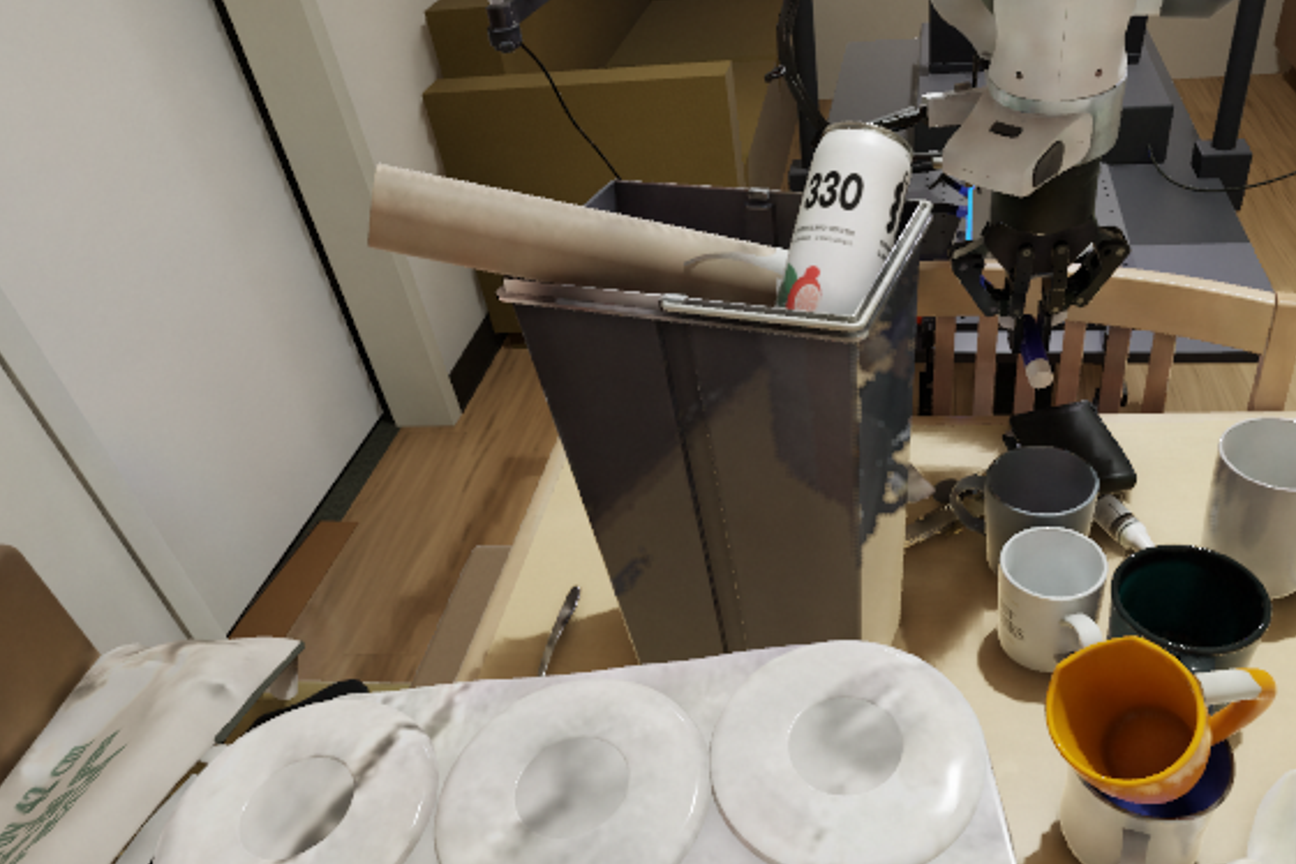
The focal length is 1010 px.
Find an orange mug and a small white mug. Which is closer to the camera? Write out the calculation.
Orange mug: at (1116, 738), depth ≈ 64.0 cm
Small white mug: at (1049, 587), depth ≈ 80.5 cm
Depths: 64.0 < 80.5
Closer to the camera: orange mug
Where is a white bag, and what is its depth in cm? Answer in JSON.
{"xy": [105, 793], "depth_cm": 96.4}
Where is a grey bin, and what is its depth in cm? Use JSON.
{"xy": [788, 428], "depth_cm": 57.2}
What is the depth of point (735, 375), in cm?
56.1
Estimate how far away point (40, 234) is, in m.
1.552
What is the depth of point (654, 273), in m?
0.575
